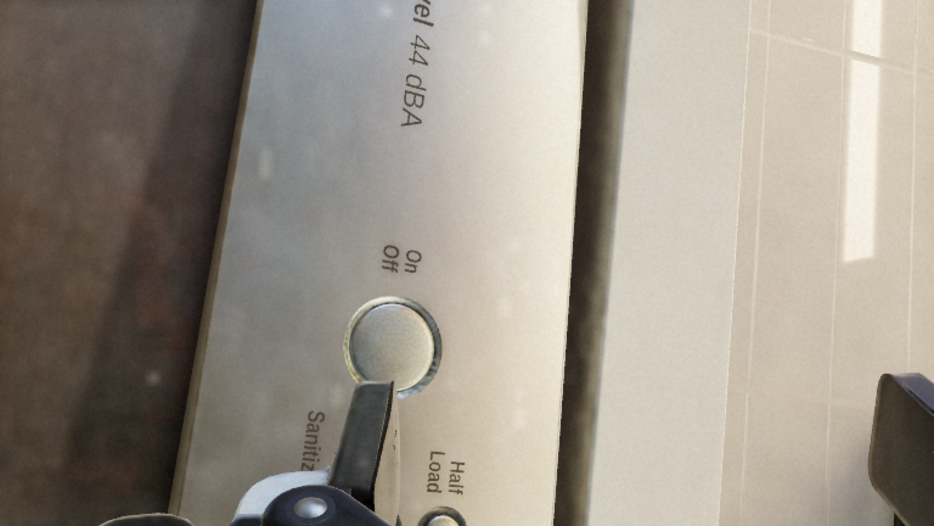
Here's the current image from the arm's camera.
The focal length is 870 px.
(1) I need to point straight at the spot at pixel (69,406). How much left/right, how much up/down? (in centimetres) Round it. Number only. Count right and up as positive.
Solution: -11, -1
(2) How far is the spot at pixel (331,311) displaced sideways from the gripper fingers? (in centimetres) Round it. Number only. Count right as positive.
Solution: -6
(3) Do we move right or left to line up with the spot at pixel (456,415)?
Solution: left
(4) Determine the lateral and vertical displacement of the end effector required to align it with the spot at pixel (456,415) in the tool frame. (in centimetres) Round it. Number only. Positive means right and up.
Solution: -3, -2
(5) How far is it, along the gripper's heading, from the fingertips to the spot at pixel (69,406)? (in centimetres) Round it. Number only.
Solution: 2
